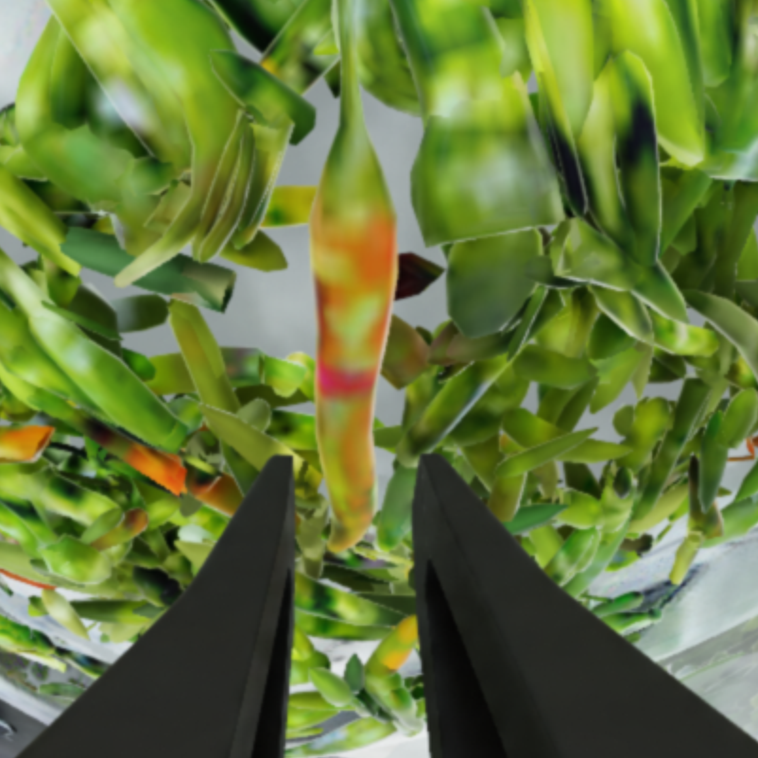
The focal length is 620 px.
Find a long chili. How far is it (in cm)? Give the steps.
Location: (337, 271)
Opposite edges: (308, 221), (396, 221)
Size in the image = 396 - 308 = 88 px
True size ≈ 1.1 cm
Distance from the camera = focal length × true size / size in the image = 620 × 1.1 / 88 = 7.8 cm
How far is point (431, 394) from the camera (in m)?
0.11
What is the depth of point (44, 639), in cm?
18.0
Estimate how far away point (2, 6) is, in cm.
8.7
